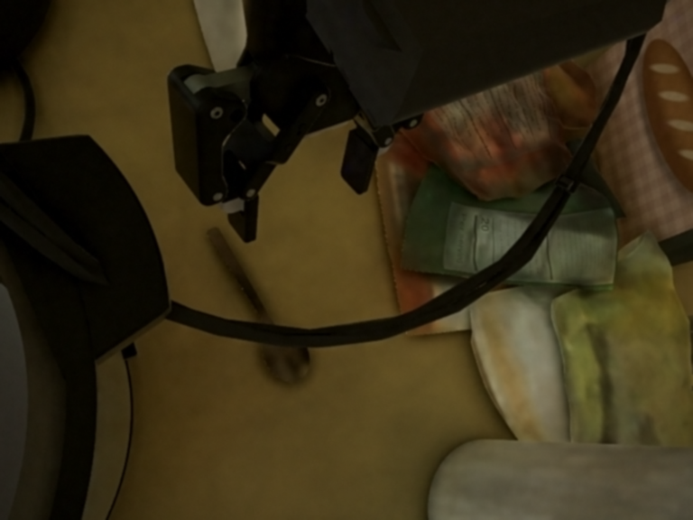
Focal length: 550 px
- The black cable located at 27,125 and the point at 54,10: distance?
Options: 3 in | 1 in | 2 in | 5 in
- 5 in
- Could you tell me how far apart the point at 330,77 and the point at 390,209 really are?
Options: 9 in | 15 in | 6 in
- 9 in
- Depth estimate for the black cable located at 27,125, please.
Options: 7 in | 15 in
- 15 in
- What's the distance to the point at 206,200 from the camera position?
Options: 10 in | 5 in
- 10 in
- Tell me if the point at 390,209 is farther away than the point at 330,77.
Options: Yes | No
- Yes
